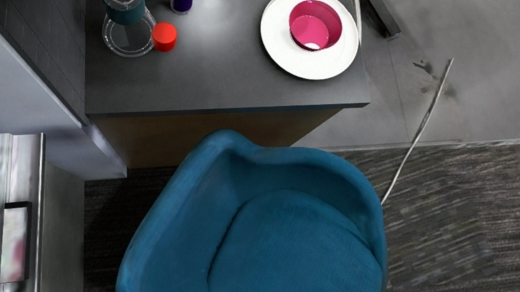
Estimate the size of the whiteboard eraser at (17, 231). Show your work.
Real size ≈ 13.6 cm
Opposite edges: (14, 282), (19, 201)
Size in pixels = √((19 - 14)² + (282 - 201)²) = 81 px
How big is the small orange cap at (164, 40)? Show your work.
Real size ≈ 6.1 cm
Opposite edges: (164, 22), (164, 52)
Size in pixels = 52 - 22 = 30 px
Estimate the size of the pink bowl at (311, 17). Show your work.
Real size ≈ 12.0 cm
Opposite edges: (289, 31), (340, 18)
Size in pixels = √((340 - 289)² + (31 - 18)²) = 53 px
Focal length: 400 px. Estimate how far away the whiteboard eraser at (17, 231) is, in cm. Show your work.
Distance = focal length × real size / size in pixels = 400 × 13.6 / 81 = 67.2 cm
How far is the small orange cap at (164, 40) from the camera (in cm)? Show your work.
Distance = focal length × real size / size in pixels = 400 × 6.1 / 30 = 81.3 cm
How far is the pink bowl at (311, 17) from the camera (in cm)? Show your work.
Distance = focal length × real size / size in pixels = 400 × 12.0 / 53 = 90.6 cm
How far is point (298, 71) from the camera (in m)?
0.855
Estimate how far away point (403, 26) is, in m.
1.967
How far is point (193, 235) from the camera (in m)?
1.056
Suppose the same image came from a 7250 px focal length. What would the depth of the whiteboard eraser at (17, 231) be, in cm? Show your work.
Distance = focal length × real size / size in pixels = 7250 × 13.6 / 81 = 1217.3 cm
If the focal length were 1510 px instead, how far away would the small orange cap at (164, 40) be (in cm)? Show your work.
Distance = focal length × real size / size in pixels = 1510 × 6.1 / 30 = 307.0 cm
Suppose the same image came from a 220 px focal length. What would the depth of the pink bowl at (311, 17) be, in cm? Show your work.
Distance = focal length × real size / size in pixels = 220 × 12.0 / 53 = 49.8 cm
